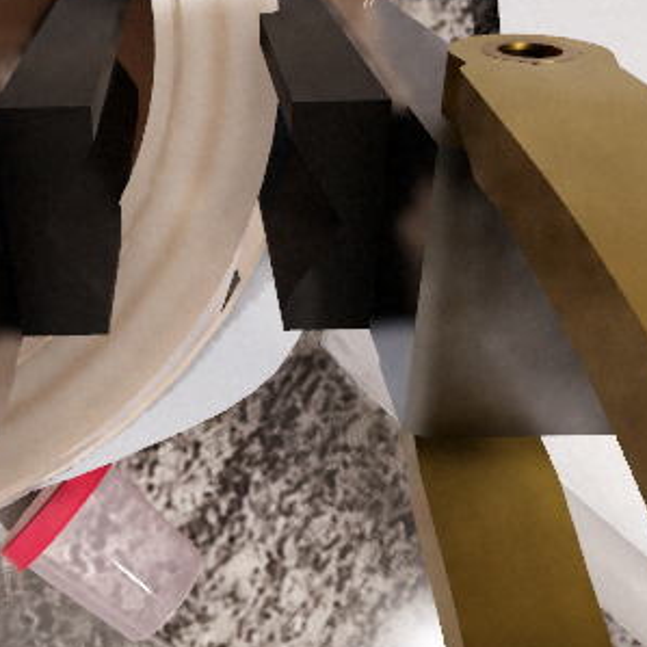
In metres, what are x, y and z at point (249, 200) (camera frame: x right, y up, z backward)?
(-0.008, 0.013, -0.094)

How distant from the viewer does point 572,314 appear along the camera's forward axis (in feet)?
0.115

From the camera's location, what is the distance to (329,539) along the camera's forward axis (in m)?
0.354

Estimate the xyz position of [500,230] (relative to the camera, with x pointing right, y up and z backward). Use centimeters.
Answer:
(1.1, 0.6, -5.9)

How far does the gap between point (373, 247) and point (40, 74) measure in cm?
3.1

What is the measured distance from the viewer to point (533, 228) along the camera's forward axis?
40 millimetres

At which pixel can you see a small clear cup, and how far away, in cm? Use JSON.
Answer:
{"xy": [122, 583], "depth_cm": 29.8}

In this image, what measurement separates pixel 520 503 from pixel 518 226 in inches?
1.02

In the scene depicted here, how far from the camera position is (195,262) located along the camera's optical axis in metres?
0.092

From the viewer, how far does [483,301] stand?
0.201 feet

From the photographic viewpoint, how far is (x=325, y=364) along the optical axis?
0.359 metres

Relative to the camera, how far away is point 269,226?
89 mm

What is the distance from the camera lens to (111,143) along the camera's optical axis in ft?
0.330
